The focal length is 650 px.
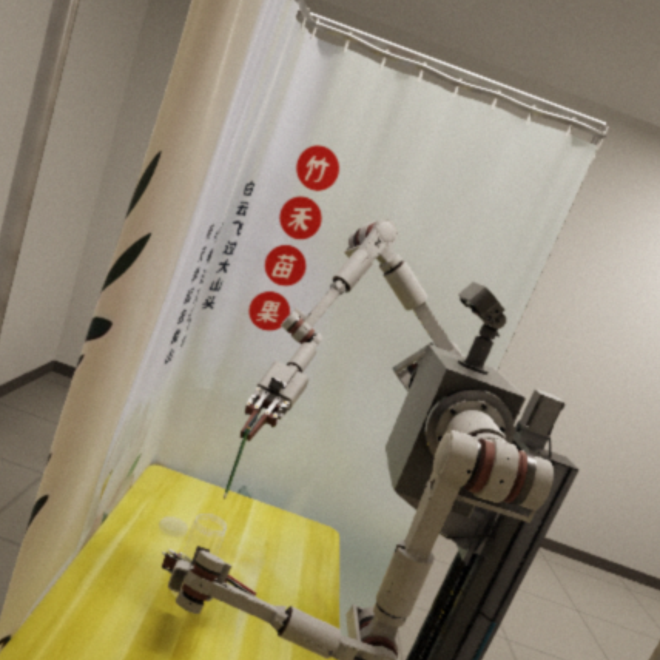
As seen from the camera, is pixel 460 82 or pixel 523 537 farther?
pixel 460 82

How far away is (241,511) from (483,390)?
86.7 cm

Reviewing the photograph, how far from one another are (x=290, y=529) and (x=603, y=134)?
4.374ft

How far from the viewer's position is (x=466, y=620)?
1427mm

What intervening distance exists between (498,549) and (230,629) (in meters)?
0.599

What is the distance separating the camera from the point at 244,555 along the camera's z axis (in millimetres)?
1570

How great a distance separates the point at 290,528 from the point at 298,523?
0.164ft

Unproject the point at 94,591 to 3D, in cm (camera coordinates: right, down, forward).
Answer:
(-47.0, 52.3, 123.3)

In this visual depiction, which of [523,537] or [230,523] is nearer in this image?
[523,537]

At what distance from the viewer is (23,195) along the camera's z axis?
73.2 cm

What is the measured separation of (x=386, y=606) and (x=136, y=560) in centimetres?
60.9

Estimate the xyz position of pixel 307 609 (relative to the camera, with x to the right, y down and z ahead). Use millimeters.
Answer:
(-52, 646, 1445)

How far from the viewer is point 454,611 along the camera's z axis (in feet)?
4.678

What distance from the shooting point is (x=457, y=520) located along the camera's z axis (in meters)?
1.395

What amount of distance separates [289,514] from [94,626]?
81.3cm

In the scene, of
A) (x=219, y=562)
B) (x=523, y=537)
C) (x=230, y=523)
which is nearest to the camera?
(x=219, y=562)

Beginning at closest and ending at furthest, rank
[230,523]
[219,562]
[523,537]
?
1. [219,562]
2. [523,537]
3. [230,523]

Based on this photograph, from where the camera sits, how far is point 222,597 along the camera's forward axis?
3.356ft

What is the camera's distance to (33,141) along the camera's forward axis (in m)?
0.721

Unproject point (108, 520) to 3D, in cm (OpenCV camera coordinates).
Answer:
(-53.2, 45.8, 149.9)

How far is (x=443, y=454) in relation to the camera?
1.028 m

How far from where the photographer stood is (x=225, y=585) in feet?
3.415
